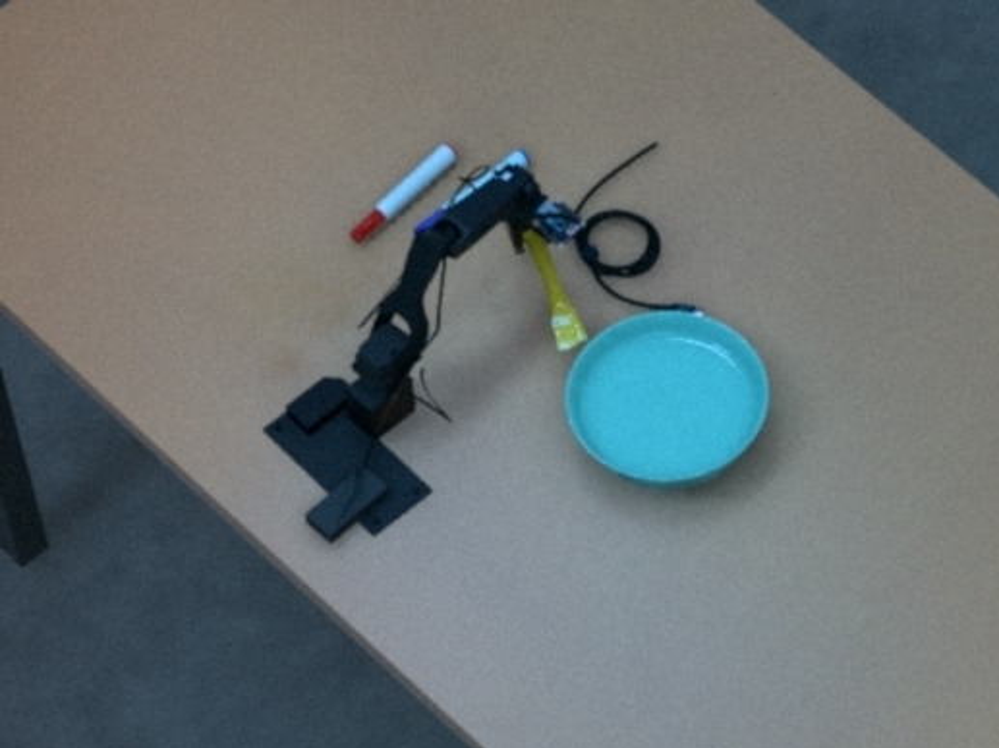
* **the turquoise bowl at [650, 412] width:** 0.18 m
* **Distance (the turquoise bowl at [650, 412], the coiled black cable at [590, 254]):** 0.20 m
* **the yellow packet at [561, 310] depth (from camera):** 4.55 m
